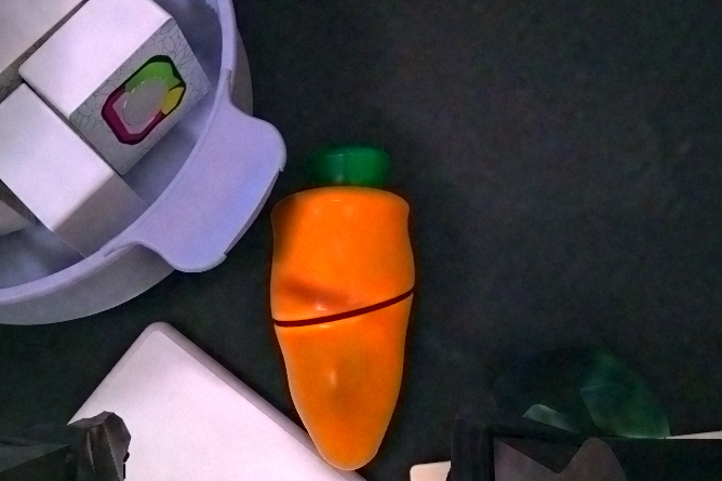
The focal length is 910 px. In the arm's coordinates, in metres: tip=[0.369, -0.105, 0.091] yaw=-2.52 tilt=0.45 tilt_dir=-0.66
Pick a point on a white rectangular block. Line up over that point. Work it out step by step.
White rectangular block: pixel (56, 196)
Going straight down, the gripper lands at: (344, 478)
Error right in the picture ≈ -0.064 m
Error up in the picture ≈ 0.065 m
Picture right, in the arm's axes = (cos(yaw), sin(yaw)) = (cos(-2.52), sin(-2.52)) = (-0.813, -0.582)
Picture up, in the arm's axes = (-sin(yaw), cos(yaw)) = (0.582, -0.813)
Move = error right * picture right + error up * picture up = -0.064 * (-0.813, -0.582) + 0.065 * (0.582, -0.813) = (0.090, -0.016) m
Target = tip + move = (0.369, -0.105) + (0.090, -0.016) = (0.459, -0.121) m
Length of the move = sqrt(0.090^2 + (-0.016)^2) = 0.091 m
Already lined up (within 0.02 m)? 0.091 >= 0.02, so no
